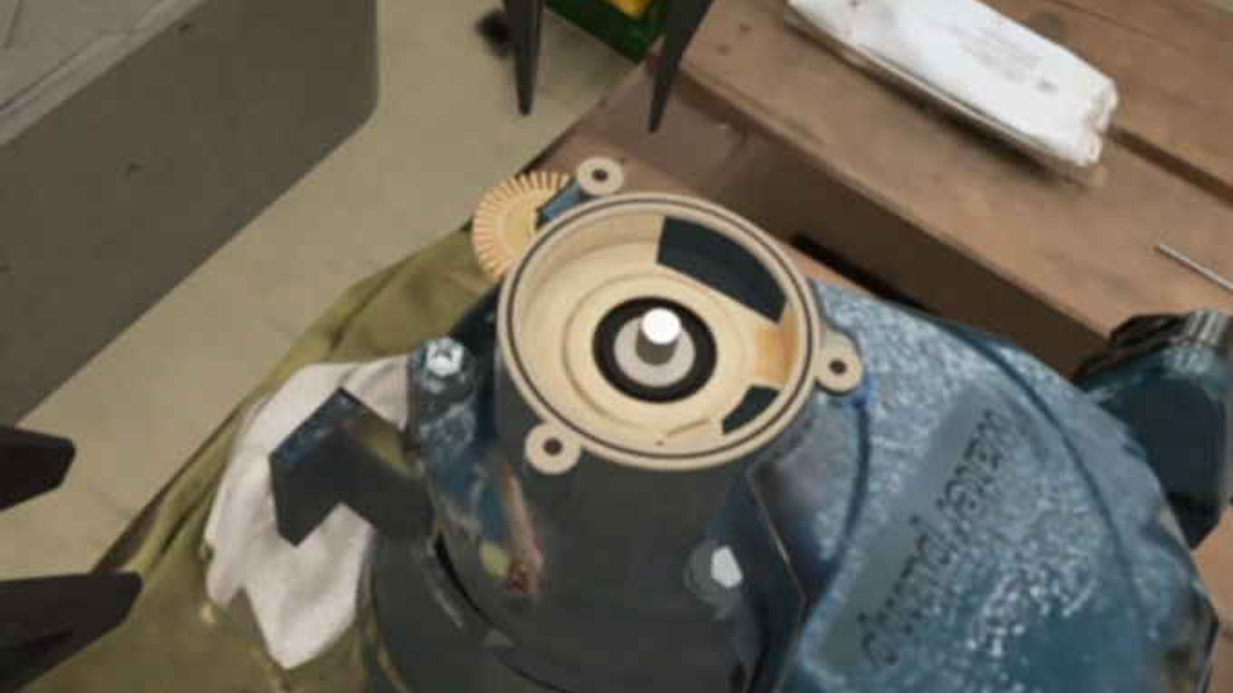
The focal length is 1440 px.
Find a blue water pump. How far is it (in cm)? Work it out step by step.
Location: (749, 521)
Endpoints: (279, 442), (1218, 618)
Apparent span = sqrt((1218 - 279)^2 + (618 - 442)^2) = 955 px
True span: about 23.0 cm
Depth = focal length * true span / apparent span = 1440 * 23.0 / 955 = 34.7 cm
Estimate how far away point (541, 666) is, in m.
0.357
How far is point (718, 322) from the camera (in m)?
0.358
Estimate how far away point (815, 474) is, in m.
0.327
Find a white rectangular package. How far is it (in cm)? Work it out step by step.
Location: (1027, 64)
Endpoints: (933, 94), (983, 5)
Apparent span = sqrt((983 - 933)^2 + (94 - 5)^2) = 102 px
True span: about 4.9 cm
Depth = focal length * true span / apparent span = 1440 * 4.9 / 102 = 69.2 cm
